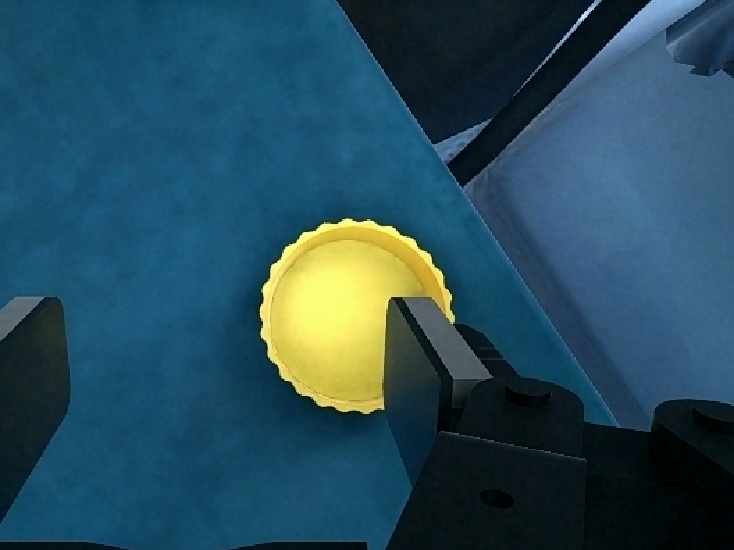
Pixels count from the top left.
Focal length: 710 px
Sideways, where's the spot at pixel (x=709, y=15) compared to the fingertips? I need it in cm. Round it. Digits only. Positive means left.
-21
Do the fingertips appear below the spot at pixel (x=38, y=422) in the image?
no
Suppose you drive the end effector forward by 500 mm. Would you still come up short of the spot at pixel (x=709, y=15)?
no
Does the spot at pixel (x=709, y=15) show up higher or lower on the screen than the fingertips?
higher
